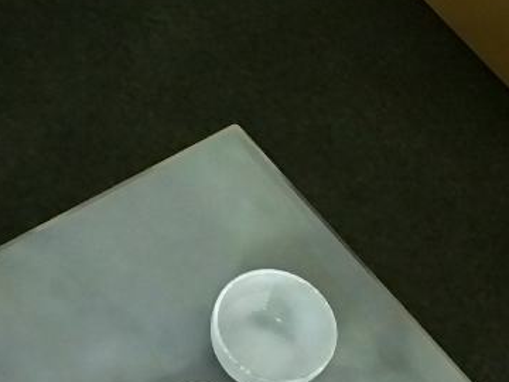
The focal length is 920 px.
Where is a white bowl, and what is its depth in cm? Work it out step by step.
Pixel: (297, 336)
Edges: (211, 330), (336, 330)
Size in the image = 336 - 211 = 125 px
Real size ≈ 14.9 cm
Distance from the camera = focal length · real size / size in the image = 920 · 14.9 / 125 = 109.7 cm
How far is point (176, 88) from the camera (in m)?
2.223
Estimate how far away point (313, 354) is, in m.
1.112
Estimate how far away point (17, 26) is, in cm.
214.7
